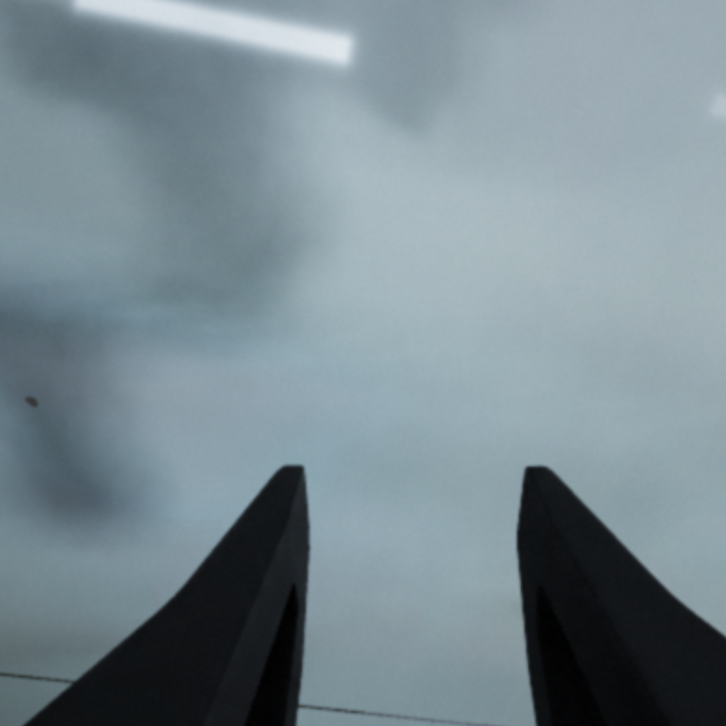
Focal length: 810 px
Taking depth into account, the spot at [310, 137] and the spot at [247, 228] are 1 in apart.
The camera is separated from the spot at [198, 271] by 7 in.
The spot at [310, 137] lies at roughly 6 in from the camera.
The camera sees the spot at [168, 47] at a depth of 5 in.
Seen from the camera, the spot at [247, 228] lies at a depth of 6 in.
